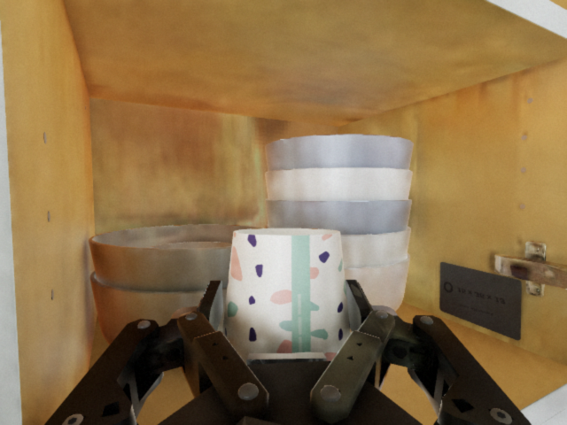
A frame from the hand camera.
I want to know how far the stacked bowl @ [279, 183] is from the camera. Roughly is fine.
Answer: ~34 cm.
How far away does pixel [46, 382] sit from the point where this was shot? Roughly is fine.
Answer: ~12 cm.
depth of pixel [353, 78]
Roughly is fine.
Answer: ~31 cm.
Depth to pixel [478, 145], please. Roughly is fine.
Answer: ~32 cm.
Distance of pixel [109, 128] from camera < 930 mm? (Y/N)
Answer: Y.
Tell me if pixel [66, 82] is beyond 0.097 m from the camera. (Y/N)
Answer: Y.
